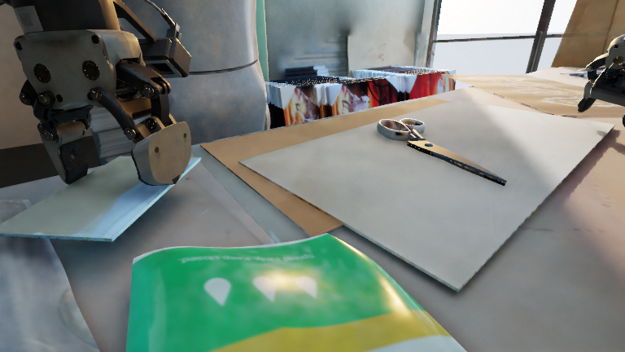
Question: Say how far the flat board located at column 408, row 209 is from the scissors located at column 405, row 131.
[A] 0.19 m
[B] 1.36 m
[C] 0.36 m
[D] 0.70 m
Answer: [A]

Question: Quick one: depth of pixel column 312, row 152?
[A] 0.40 m
[B] 0.57 m
[C] 0.83 m
[D] 0.27 m
Answer: [A]

Question: whats closer to the camera the flat board located at column 408, row 209 or the scissors located at column 405, row 131
[A] the flat board
[B] the scissors
Answer: [A]

Question: Camera-to-pixel column 46, row 259 range?
[A] 0.43 m
[B] 0.21 m
Answer: [B]

Question: Give me the depth of pixel column 441, row 231.
[A] 0.08 m
[B] 0.14 m
[C] 0.24 m
[D] 0.04 m
Answer: [C]

Question: How much more remote from the camera is pixel column 149, row 32 than pixel column 170, row 300?
[A] 0.15 m
[B] 0.21 m
[C] 0.30 m
[D] 0.43 m
Answer: [A]

Question: Tell me how far into the scene pixel column 172, row 175 sits, measured from the camera.
[A] 0.25 m
[B] 0.40 m
Answer: [A]

Question: Calculate the distance from pixel column 312, row 152 to pixel column 170, row 300.
[A] 0.19 m
[B] 0.27 m
Answer: [B]

